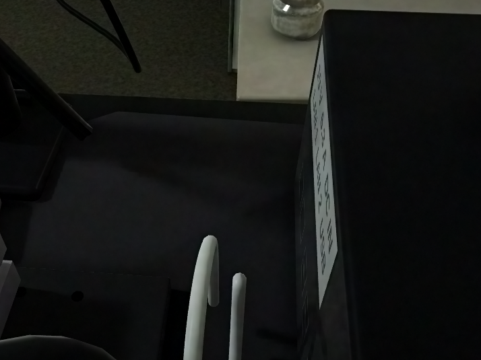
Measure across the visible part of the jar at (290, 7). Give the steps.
Real span ≈ 7.8 cm
Endpoints: (272, 5), (323, 11)
Apparent span = √((323 − 272)² + (11 − 5)²) = 51 px
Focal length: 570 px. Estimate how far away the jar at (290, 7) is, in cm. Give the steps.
Depth = focal length × real span / apparent span = 570 × 7.8 / 51 = 87.2 cm
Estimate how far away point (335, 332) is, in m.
0.152
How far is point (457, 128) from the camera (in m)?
0.174
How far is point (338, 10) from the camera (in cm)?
21.7
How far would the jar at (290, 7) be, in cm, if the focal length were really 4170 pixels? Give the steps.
Depth = focal length × real span / apparent span = 4170 × 7.8 / 51 = 637.8 cm
